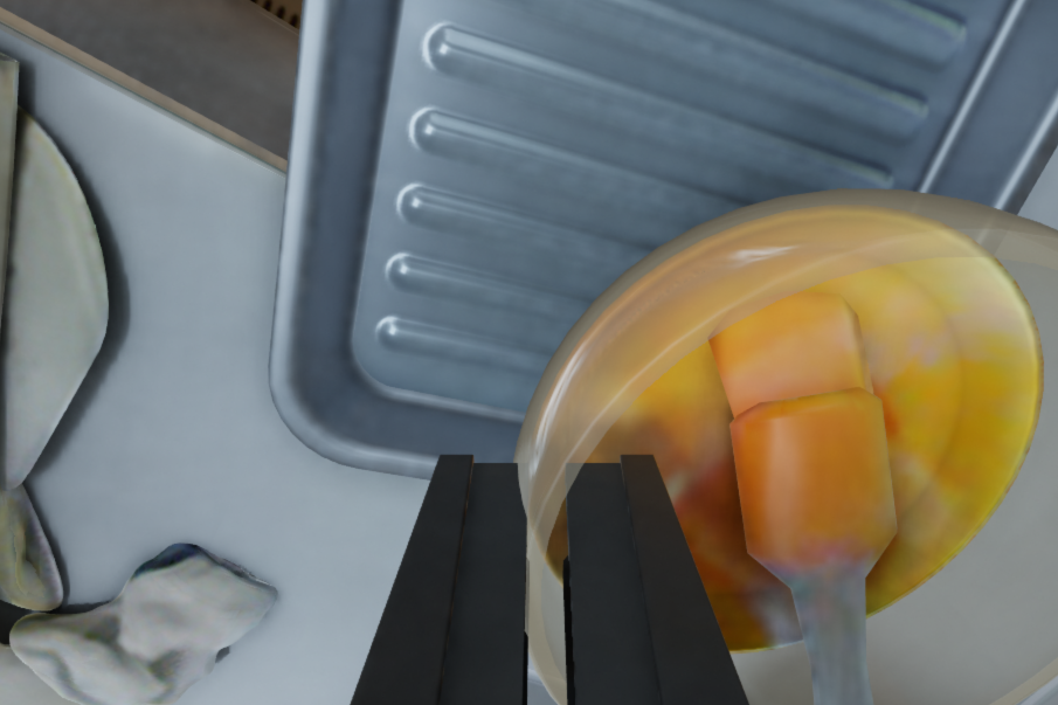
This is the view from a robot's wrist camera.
**Question:** I need the width of the white rag located at (157, 620). [m]
**Answer:** around 0.070 m

**Question:** Checking: how far is the basting brush located at (806, 427) from my camera right now (m)?
**Answer:** around 0.103 m

**Question:** What is the depth value of the white rag located at (157, 620) (m)?
**Answer:** around 0.359 m

